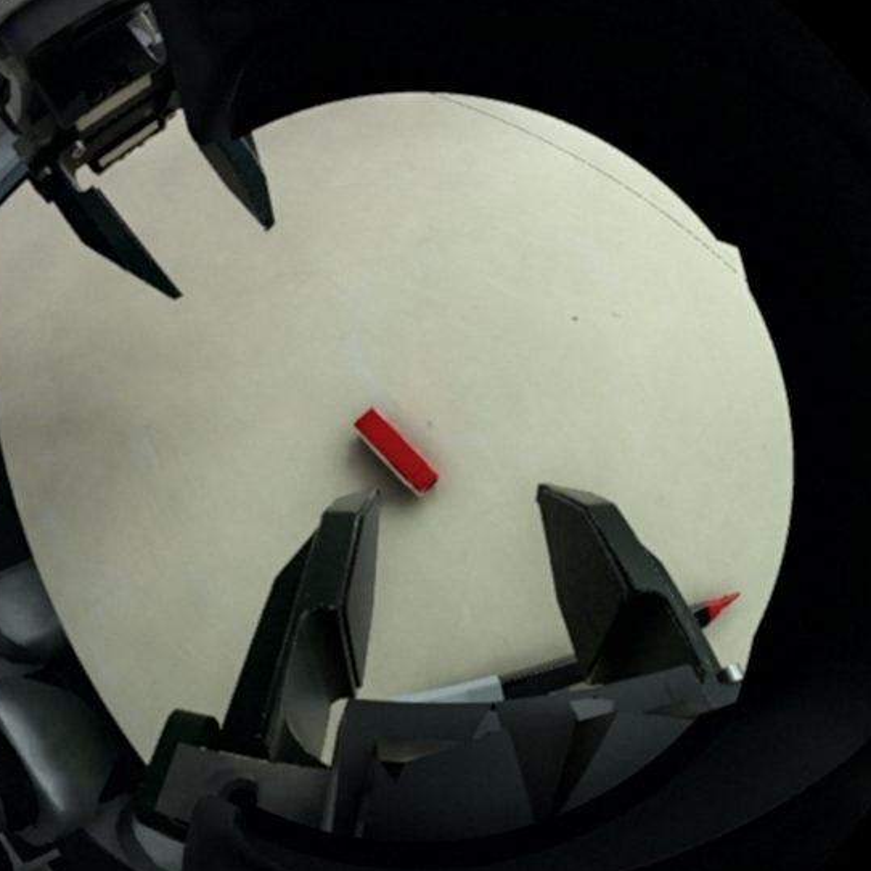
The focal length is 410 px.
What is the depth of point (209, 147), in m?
0.111
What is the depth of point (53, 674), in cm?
24.4
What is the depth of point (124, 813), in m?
0.188
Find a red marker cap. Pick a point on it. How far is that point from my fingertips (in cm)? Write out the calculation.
Where the fingertips would meet: at (460, 493), depth ≈ 11.0 cm
Red marker cap: at (415, 473), depth ≈ 14.1 cm
Ahead = object depth - fingertip depth = 14.1 - 11.0 = 3.1 cm
Right of the fingertips ≈ -1.0 cm
Down from the fingertips ≈ -0.4 cm
Straight-line distance = sqrt(ahead^2 + right^2 + down^2) = sqrt(3.1^2 + (-1.0)^2 + (-0.4)^2) = 3.3 cm
